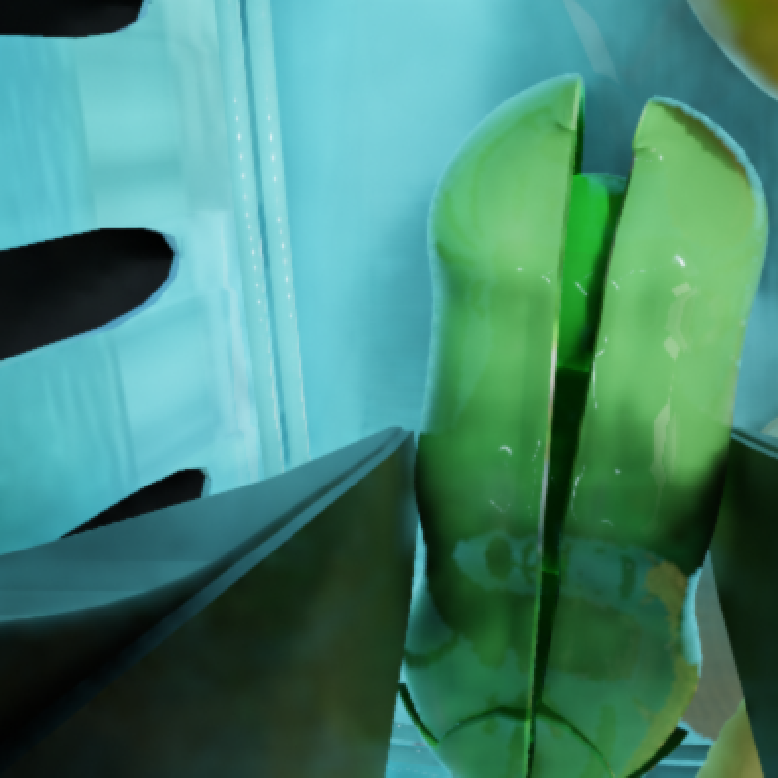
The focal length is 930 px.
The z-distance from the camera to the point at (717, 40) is eighty-one millimetres.
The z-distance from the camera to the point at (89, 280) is one hundred thirty-one millimetres.
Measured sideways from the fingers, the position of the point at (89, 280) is sixty-four millimetres left.
